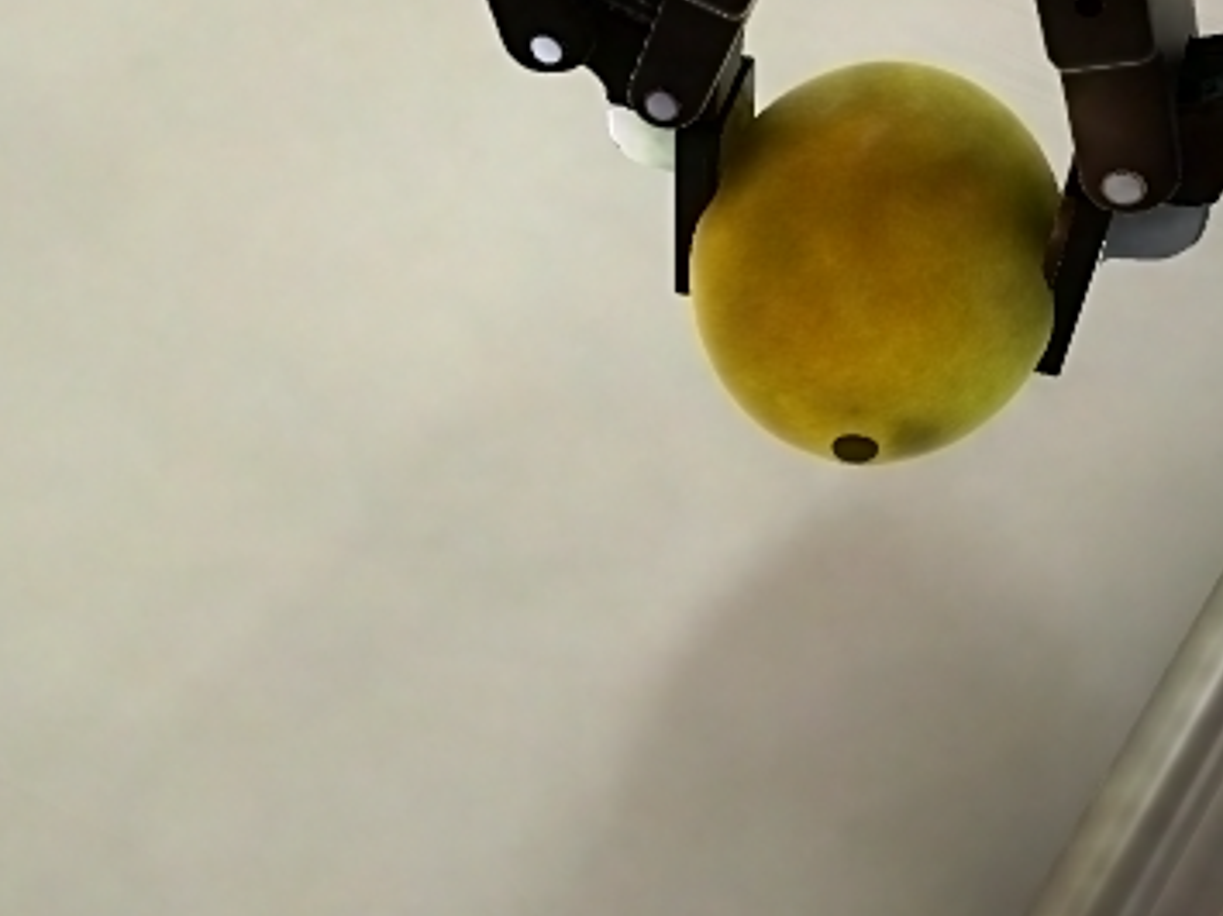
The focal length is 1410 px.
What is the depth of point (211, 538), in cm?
30.7
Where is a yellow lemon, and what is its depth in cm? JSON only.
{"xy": [862, 180], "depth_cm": 20.3}
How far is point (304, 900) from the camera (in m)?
0.257
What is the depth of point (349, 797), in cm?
26.6
